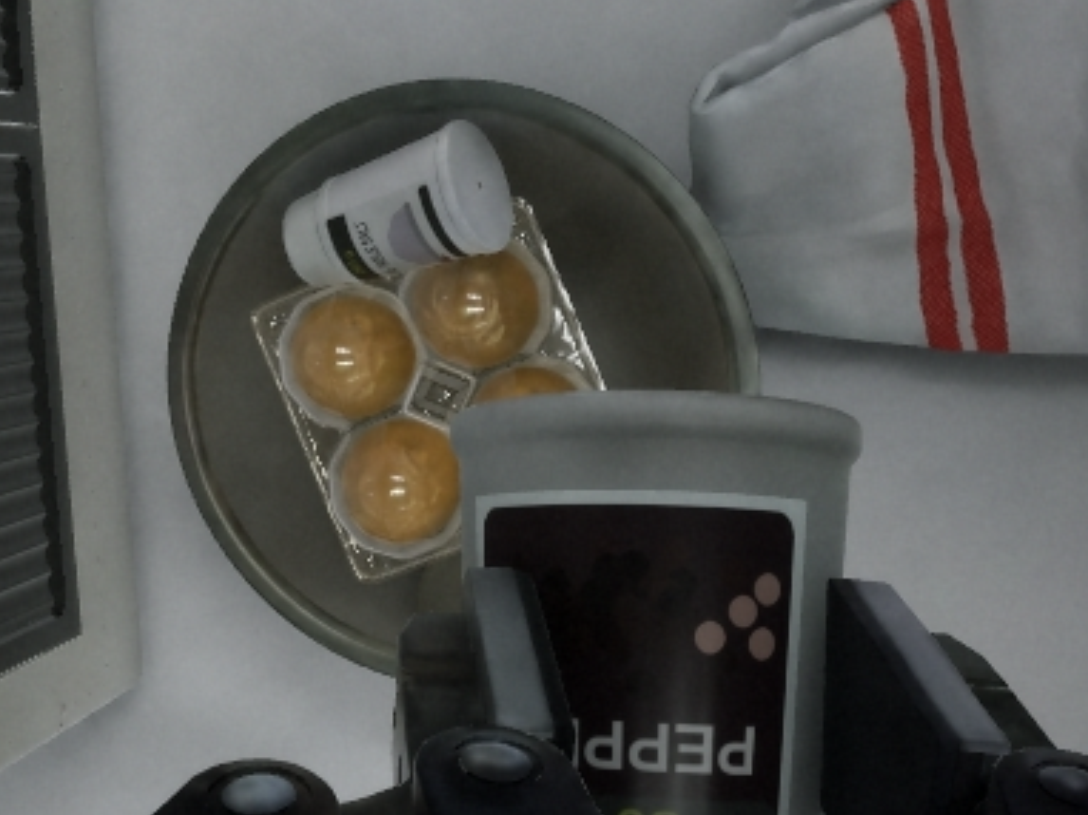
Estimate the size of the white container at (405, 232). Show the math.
True span ≈ 7.6 cm
Opposite edges: (282, 231), (506, 179)
Span in the image = sqrt((506 - 282)^2 + (231 - 179)^2) = 230 px
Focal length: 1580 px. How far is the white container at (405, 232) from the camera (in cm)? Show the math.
Depth = focal length * true span / span in the image = 1580 * 7.6 / 230 = 52.2 cm
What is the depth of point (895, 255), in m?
0.51
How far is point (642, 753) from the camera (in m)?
0.15
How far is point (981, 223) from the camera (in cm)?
50.4
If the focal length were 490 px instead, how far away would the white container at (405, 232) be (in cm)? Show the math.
Depth = focal length * true span / span in the image = 490 * 7.6 / 230 = 16.2 cm
